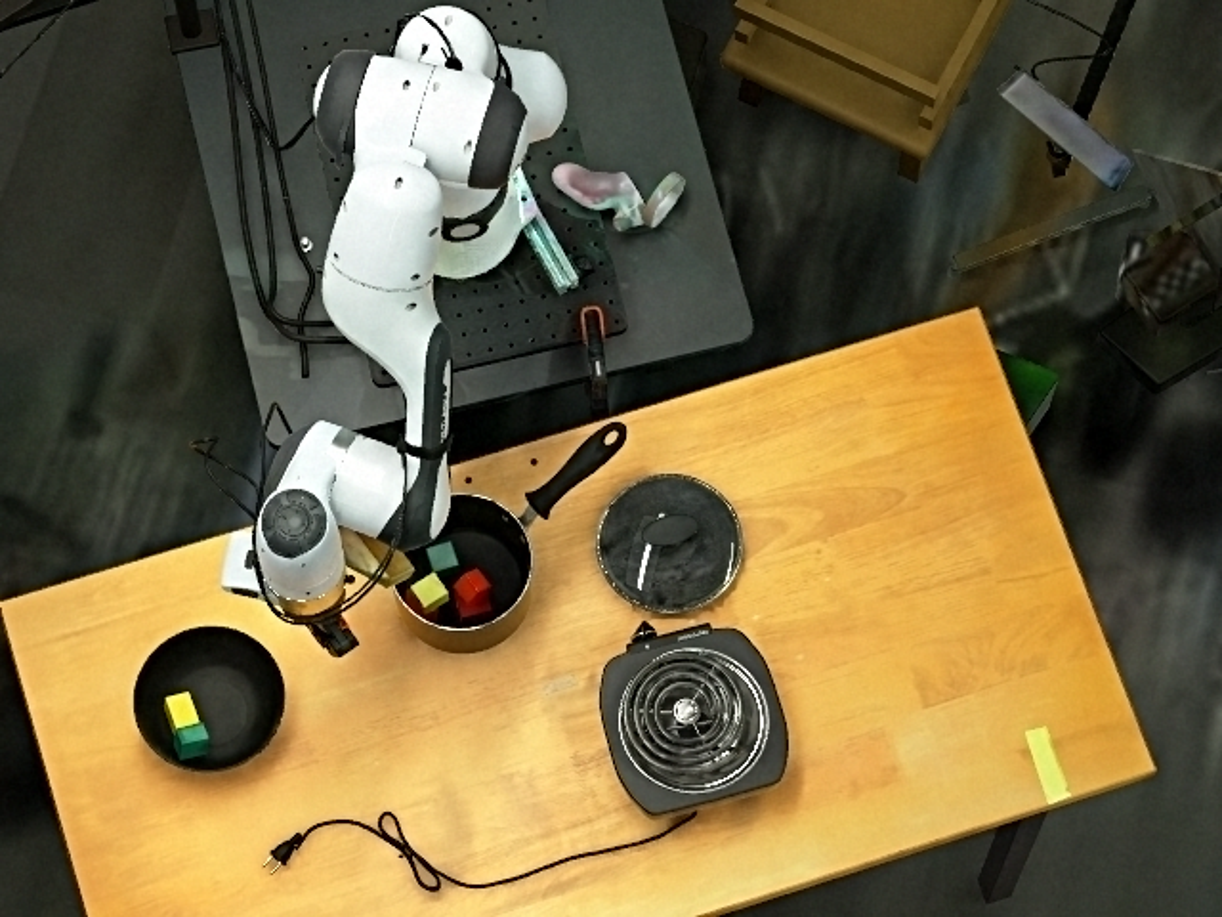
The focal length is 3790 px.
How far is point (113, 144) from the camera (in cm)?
536.6
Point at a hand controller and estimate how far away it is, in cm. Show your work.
Location: (600, 193)
Edge pixels: (567, 194), (675, 204)
Span in pixels = √((675 - 567)² + (204 - 194)²) = 108 px
Physical span ≈ 13.2 cm
Distance from the camera = focal length · physical span / span in pixels = 3790 · 13.2 / 108 = 463.2 cm
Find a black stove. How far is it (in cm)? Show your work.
Location: (699, 747)
Edge pixels: (671, 632), (715, 806)
Span in pixels = √((715 - 671)² + (806 - 632)²) = 179 px
Physical span ≈ 20.6 cm
Distance from the camera = focal length · physical span / span in pixels = 3790 · 20.6 / 179 = 436.2 cm
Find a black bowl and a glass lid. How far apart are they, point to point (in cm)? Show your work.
Black bowl: pixel (230, 684), depth ≈ 432.2 cm
Glass lid: pixel (644, 556), depth ≈ 435.3 cm
Difference across the image ≈ 49.5 cm
Depth difference = 435.3 - 432.2 = 3.1 cm
Distance = √(difference across the image² + depth difference²) = √(49.5² + 3.1²) = 49.6 cm
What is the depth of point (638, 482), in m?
4.40
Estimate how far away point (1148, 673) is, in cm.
510.1
